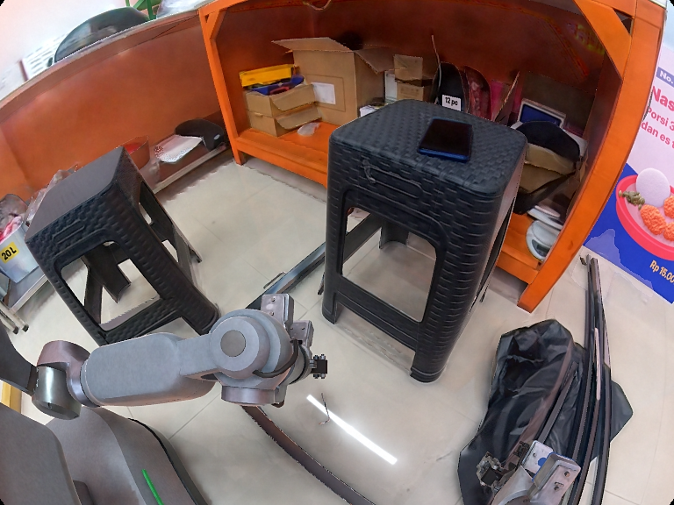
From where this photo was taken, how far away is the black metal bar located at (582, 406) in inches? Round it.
19
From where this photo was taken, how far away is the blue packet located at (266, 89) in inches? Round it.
46
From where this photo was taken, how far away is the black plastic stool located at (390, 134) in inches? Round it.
16
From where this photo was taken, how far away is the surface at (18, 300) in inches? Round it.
28
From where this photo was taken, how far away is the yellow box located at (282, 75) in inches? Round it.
47
